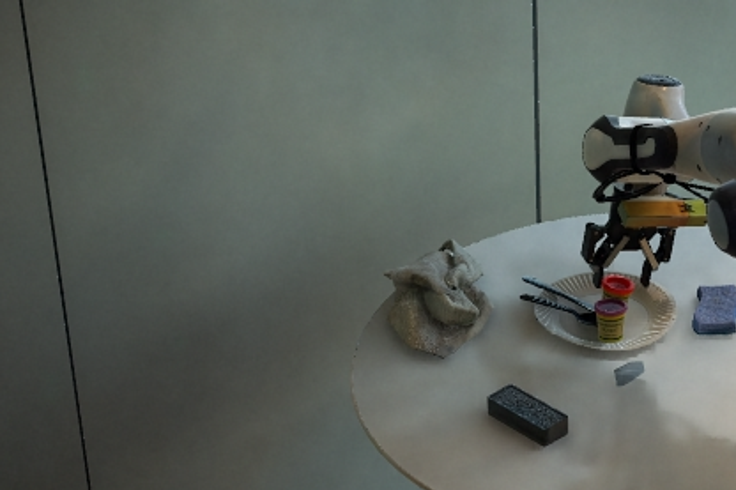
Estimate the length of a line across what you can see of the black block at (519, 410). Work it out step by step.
Physical size ~ 13.0 cm
Edges: (491, 394), (564, 435)
Size in the image = sqrt((564 - 491)**2 + (435 - 394)**2) = 84 px
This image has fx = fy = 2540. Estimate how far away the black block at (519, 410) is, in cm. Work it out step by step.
Depth = focal length * physical size / size in the image = 2540 * 13.0 / 84 = 393.1 cm
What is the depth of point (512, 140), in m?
4.498
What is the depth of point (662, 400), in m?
3.794
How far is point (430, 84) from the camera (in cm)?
430.1
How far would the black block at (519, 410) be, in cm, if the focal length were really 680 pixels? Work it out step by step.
Depth = focal length * physical size / size in the image = 680 * 13.0 / 84 = 105.2 cm
